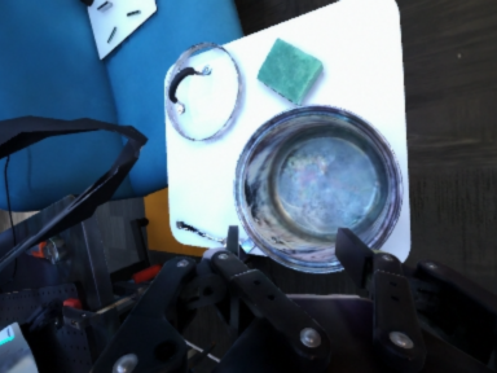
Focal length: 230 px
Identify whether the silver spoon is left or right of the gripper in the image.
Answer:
left
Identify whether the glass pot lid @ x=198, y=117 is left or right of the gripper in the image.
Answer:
left
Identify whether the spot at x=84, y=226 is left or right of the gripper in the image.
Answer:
left
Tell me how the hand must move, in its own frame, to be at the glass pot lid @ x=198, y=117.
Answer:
left 10.6 cm / up 9.4 cm / forward 26.8 cm
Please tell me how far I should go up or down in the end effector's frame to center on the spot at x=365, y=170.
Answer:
up 2.3 cm
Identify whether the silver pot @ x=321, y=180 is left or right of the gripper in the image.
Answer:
right
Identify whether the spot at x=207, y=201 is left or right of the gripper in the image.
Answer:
left
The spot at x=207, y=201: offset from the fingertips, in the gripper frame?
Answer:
left 9.7 cm / down 5.7 cm / forward 26.7 cm
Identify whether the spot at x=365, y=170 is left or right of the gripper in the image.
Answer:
right
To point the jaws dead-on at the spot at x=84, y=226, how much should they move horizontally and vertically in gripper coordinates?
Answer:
left 30.3 cm / down 8.7 cm
